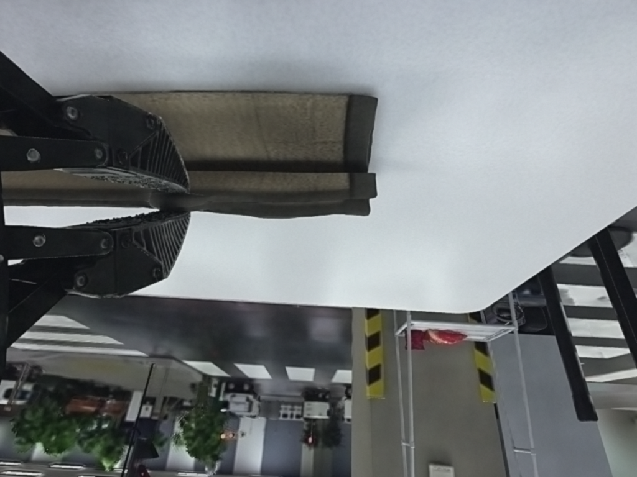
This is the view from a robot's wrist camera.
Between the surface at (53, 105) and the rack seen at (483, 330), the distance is 203 centimetres.
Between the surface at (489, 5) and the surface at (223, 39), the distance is 13 centimetres.
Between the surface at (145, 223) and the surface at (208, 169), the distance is 13 centimetres.
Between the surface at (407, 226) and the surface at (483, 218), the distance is 7 centimetres.
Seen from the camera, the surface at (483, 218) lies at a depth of 31 centimetres.
